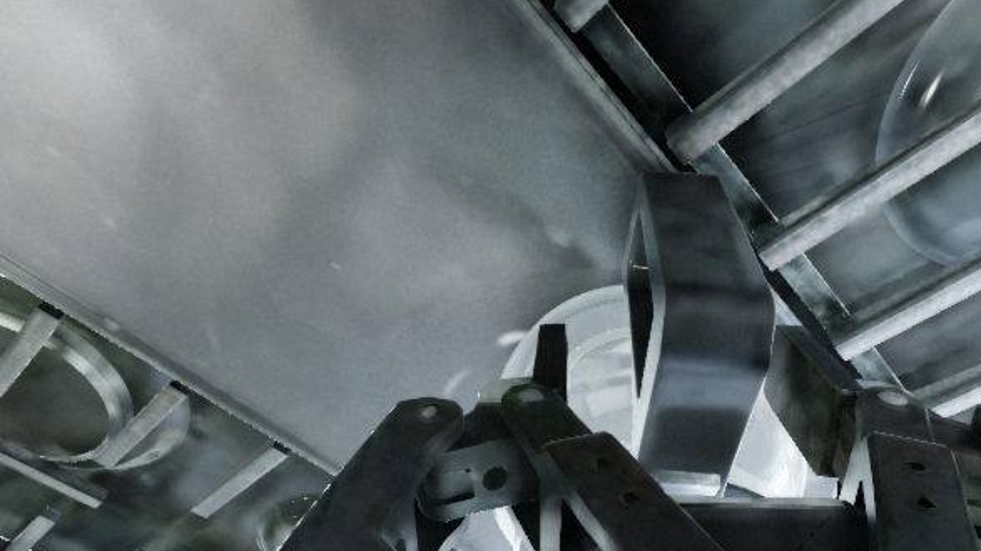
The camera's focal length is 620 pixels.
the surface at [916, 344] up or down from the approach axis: Down.
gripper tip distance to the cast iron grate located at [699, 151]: 81mm.
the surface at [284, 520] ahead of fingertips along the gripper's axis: 182mm.
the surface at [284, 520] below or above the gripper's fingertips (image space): Below.
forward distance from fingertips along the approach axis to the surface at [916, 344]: 139mm.
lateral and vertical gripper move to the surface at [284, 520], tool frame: Left by 212mm, down by 217mm.
